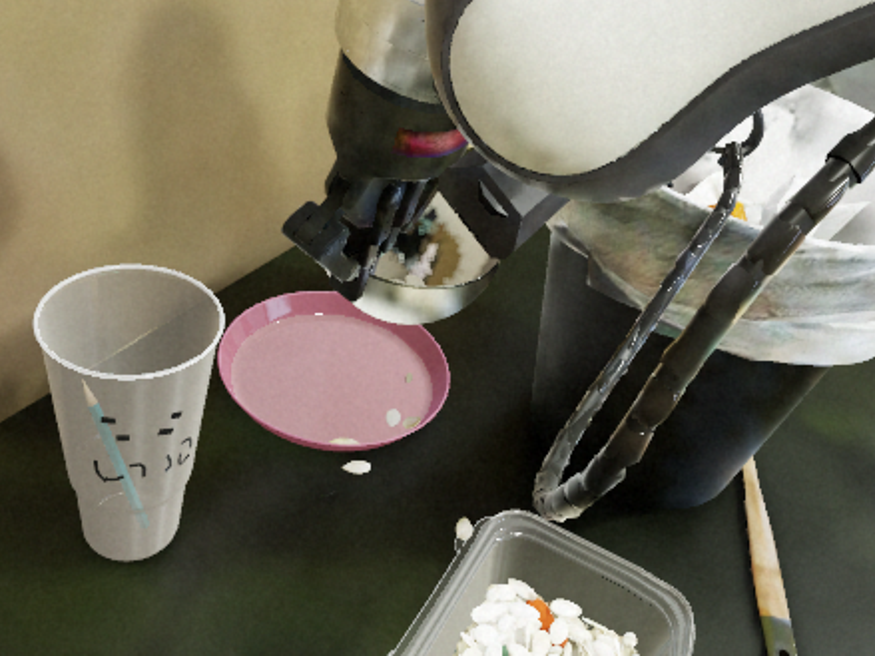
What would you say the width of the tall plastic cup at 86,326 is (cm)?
The width across the tall plastic cup at 86,326 works out to 8.2 centimetres.
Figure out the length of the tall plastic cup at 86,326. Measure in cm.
The overall length of the tall plastic cup at 86,326 works out to 17.3 centimetres.
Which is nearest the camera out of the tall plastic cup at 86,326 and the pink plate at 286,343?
Between the pink plate at 286,343 and the tall plastic cup at 86,326, the nearer to the camera turns out to be the tall plastic cup.
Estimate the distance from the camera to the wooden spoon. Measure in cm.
Looking through the camera, the wooden spoon is about 67.2 centimetres away.
